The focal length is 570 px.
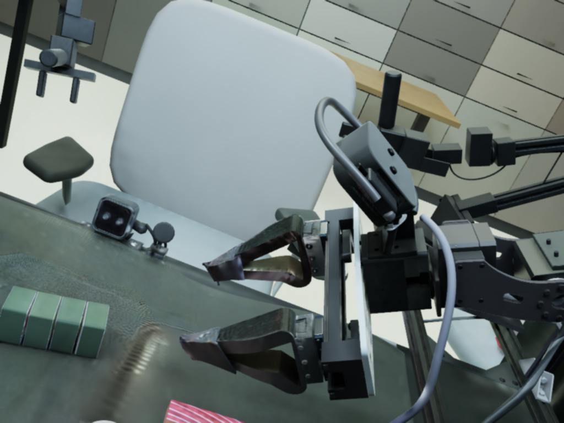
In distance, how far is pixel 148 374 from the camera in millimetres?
545

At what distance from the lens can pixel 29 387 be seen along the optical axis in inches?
18.96

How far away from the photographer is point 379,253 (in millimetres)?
349

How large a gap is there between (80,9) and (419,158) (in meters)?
0.548

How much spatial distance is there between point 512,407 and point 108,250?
0.516 meters

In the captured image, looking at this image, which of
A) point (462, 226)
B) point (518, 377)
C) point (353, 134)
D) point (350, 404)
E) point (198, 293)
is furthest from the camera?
point (518, 377)

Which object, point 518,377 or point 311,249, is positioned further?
point 518,377

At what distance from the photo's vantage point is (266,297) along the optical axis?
742mm

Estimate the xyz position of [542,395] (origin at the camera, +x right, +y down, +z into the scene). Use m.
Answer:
(0.335, 0.237, 0.734)

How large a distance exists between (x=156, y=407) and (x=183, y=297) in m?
0.176

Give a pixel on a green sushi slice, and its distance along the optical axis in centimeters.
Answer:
(74, 318), 51.9 centimeters

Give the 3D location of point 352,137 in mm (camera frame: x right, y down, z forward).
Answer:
(41, -43, 332)

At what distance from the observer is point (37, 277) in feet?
1.996

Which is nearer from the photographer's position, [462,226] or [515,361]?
[462,226]

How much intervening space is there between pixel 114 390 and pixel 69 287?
0.495ft

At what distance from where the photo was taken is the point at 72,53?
2.781 feet

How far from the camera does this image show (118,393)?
0.511 m

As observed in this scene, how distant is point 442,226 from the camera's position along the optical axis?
1.204 feet
